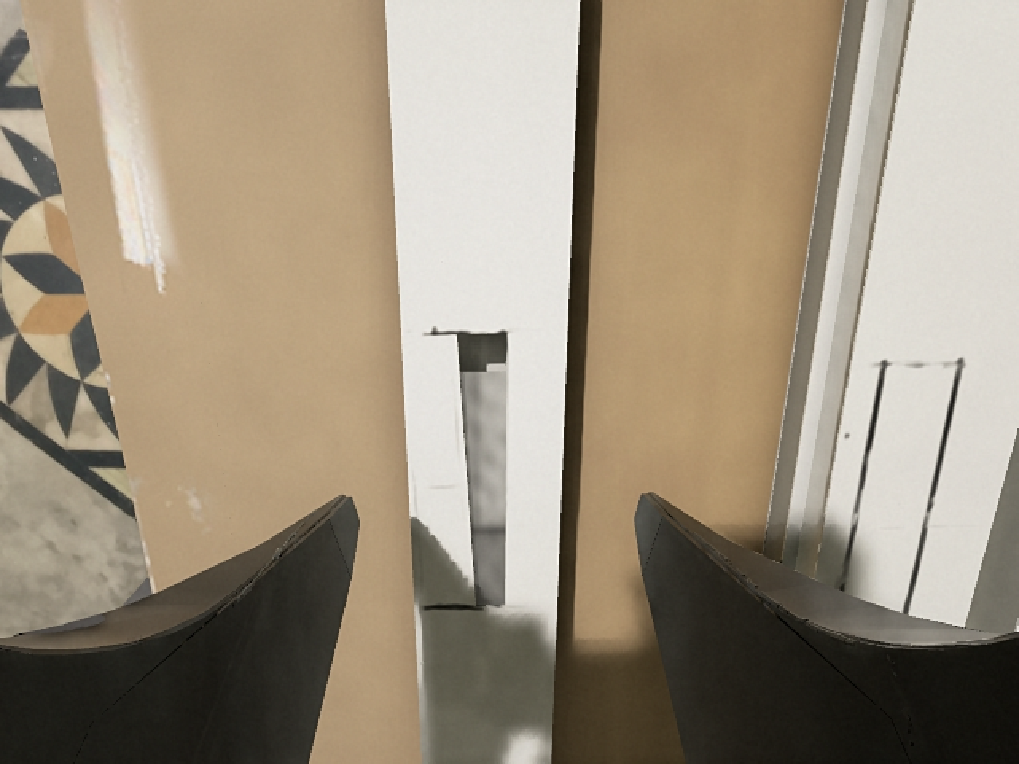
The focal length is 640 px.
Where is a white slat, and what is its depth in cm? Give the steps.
Pixel: (478, 222)
Edge pixels: (404, 382), (565, 382)
Size in the image = 565 − 404 = 161 px
Real size ≈ 4.2 cm
Distance from the camera = focal length × real size / size in the image = 640 × 4.2 / 161 = 16.7 cm
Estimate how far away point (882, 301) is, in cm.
14.0
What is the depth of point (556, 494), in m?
0.175
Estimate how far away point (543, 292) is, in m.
0.157
